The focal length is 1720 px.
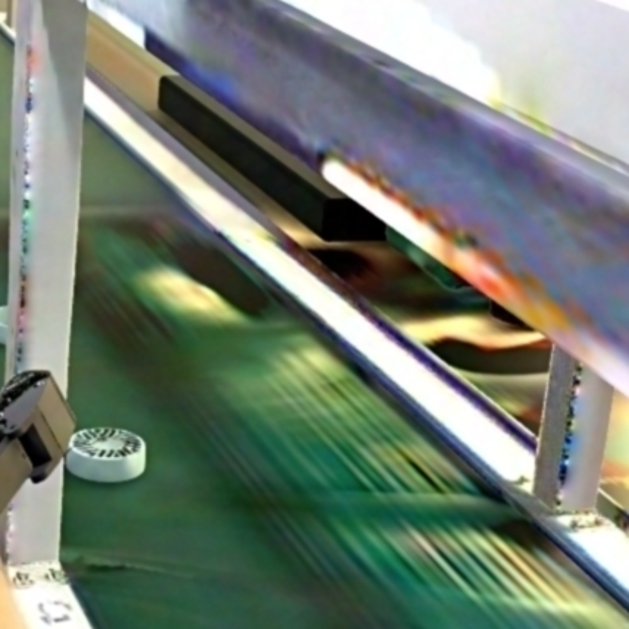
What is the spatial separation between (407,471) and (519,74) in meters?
1.00

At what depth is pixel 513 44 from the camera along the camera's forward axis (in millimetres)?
513

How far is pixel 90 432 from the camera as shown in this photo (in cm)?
145.7

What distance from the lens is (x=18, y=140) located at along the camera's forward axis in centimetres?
115.6

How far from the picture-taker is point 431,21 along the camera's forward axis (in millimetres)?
563

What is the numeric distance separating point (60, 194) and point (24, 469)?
17.76 inches

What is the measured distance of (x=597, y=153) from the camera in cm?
48.1

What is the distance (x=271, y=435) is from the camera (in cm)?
153.2

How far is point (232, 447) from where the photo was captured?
59.07 inches

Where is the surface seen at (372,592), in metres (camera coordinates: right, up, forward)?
(0.043, -0.206, 1.278)

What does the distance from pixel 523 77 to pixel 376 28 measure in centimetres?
10.6

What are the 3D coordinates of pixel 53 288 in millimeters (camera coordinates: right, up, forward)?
(-180, 18, 1186)

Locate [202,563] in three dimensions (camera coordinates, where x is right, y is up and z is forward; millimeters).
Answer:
(-84, -187, 1295)

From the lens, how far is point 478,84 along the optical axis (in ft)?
1.76

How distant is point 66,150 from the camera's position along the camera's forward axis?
115.5 cm
